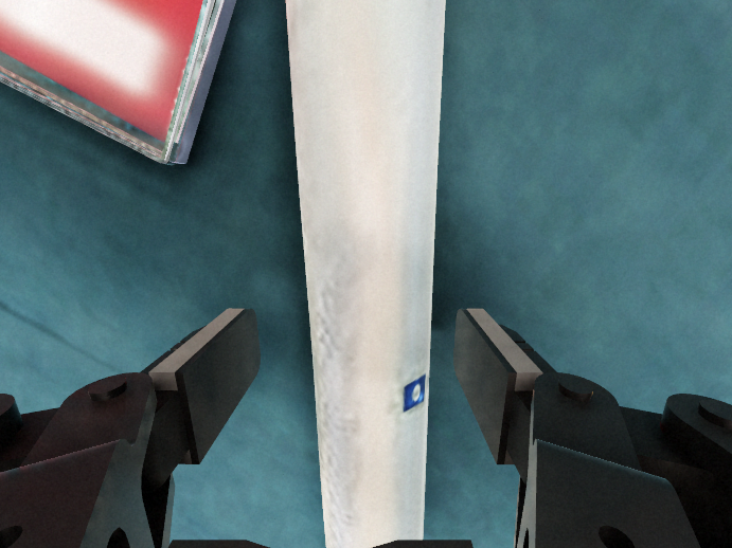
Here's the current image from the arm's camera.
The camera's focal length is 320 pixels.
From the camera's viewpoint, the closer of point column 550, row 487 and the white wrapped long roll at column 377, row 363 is point column 550, row 487.
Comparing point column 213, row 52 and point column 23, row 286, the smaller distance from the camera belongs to point column 213, row 52.
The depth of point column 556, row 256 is 10.8 centimetres.
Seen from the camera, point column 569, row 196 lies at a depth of 10.2 centimetres.
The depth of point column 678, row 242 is 10.4 centimetres.
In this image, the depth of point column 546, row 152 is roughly 9.9 centimetres.
